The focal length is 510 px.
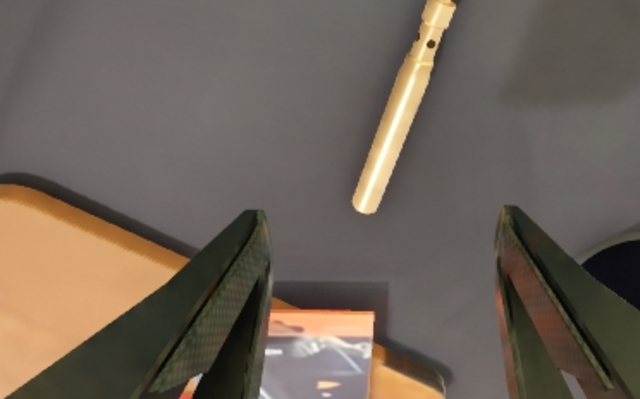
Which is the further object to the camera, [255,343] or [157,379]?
[255,343]

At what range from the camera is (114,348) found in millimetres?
75

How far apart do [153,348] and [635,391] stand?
64mm

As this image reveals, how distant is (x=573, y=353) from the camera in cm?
6.8

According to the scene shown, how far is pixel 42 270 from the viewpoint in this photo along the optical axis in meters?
0.263

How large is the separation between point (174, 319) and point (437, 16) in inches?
5.64

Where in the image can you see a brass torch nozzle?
[372, 183]

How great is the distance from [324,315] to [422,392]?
0.331 ft

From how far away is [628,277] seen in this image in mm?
230

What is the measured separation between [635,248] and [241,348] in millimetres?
221

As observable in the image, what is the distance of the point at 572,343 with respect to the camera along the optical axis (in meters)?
0.068

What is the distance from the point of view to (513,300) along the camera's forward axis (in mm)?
107

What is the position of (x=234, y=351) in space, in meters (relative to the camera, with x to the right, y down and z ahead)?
(-0.017, 0.032, 0.110)

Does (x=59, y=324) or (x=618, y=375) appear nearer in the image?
(x=618, y=375)

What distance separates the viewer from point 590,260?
252mm

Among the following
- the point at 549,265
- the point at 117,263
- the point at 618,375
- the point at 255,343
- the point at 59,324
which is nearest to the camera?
the point at 618,375

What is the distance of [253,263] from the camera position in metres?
0.103

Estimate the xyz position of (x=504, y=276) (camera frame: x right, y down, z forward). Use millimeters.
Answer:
(43, 18, 113)
